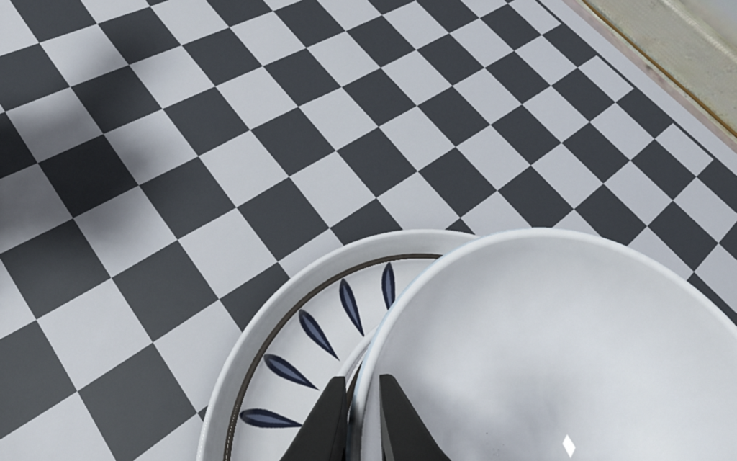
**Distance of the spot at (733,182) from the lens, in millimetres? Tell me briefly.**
Around 364 millimeters.

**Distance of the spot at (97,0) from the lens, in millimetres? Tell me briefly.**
Around 321 millimeters.

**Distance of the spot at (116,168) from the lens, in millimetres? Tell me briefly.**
Around 272 millimeters.

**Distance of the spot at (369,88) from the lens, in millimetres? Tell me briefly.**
Around 336 millimeters.

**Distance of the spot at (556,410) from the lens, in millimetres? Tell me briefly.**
Around 156 millimeters.

